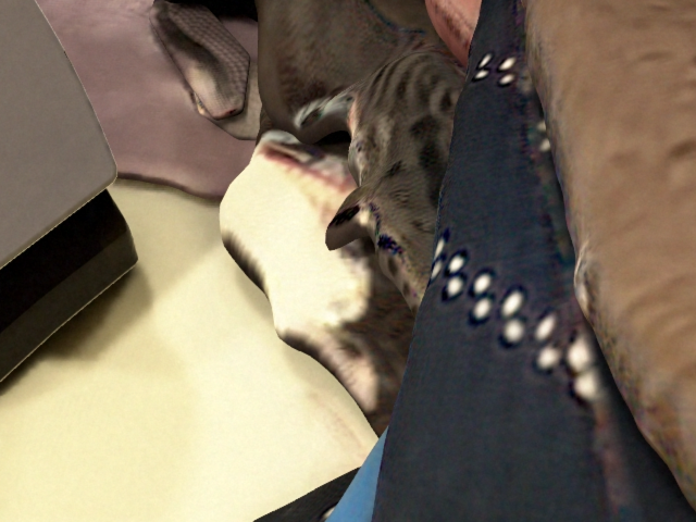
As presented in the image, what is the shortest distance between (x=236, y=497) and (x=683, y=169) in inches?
7.28

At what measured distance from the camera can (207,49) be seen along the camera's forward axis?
363mm

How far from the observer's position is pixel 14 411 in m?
0.24

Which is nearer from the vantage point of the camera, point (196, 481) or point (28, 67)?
point (28, 67)

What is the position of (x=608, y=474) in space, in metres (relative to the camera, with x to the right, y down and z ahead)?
(0.047, 0.039, 0.109)

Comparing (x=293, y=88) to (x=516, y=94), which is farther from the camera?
(x=293, y=88)

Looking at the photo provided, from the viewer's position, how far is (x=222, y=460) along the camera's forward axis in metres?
0.23

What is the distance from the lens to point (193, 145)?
0.32 m

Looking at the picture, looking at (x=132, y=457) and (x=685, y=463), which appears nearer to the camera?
(x=685, y=463)

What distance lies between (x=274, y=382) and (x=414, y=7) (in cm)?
18.7

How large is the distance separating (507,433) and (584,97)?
0.08 metres

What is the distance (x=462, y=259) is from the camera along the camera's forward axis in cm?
15.6

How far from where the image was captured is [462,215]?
16.5 cm

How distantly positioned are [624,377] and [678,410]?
0.01 m

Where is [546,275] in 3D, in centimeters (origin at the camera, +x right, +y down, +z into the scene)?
(4.6, 0.3, 14.0)

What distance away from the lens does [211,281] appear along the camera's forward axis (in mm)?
280

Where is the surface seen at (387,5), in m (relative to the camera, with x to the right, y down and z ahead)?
(0.019, -0.121, 0.282)

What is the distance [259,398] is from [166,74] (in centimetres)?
21.7

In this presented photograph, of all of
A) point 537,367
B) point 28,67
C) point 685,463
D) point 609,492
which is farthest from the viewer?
point 28,67

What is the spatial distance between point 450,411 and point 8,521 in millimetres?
178

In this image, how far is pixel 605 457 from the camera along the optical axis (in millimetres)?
112

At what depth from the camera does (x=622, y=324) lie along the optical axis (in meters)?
0.10

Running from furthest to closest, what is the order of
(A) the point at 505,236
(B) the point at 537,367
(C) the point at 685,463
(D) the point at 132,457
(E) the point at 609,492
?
(D) the point at 132,457 → (A) the point at 505,236 → (B) the point at 537,367 → (E) the point at 609,492 → (C) the point at 685,463
